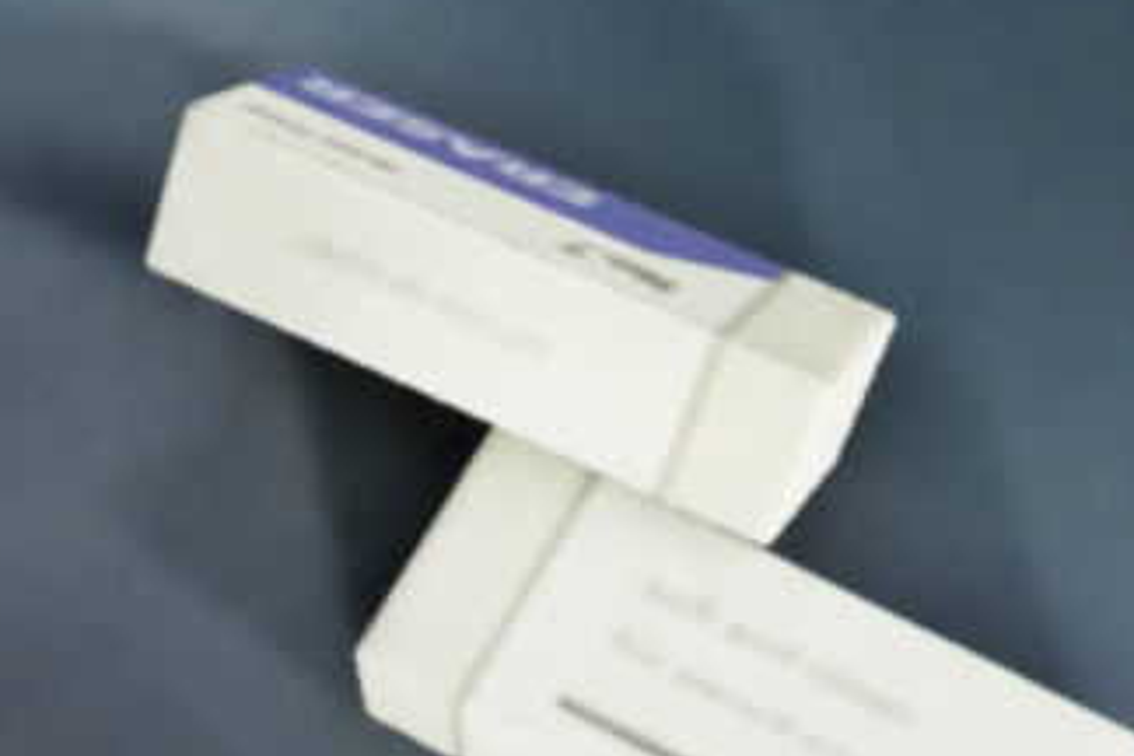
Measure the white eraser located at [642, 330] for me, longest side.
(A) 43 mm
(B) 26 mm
(A) 43 mm
